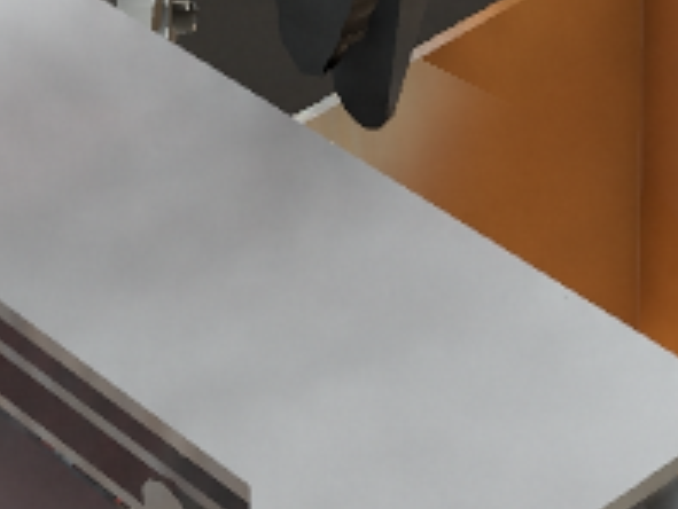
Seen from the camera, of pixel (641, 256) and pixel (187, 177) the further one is pixel (641, 256).
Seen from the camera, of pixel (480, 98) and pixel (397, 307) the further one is pixel (480, 98).
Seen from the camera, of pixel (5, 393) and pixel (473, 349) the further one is pixel (5, 393).
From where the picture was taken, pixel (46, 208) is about 26.7 cm away.
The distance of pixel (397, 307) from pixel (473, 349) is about 0.9 cm.
